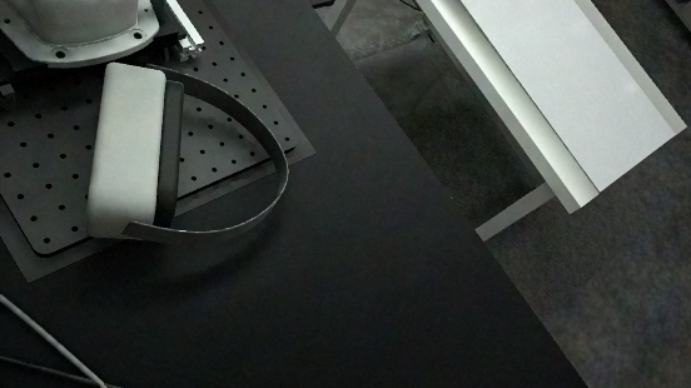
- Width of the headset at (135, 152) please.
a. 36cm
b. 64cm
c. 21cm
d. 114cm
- c
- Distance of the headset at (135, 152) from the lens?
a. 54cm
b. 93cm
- a
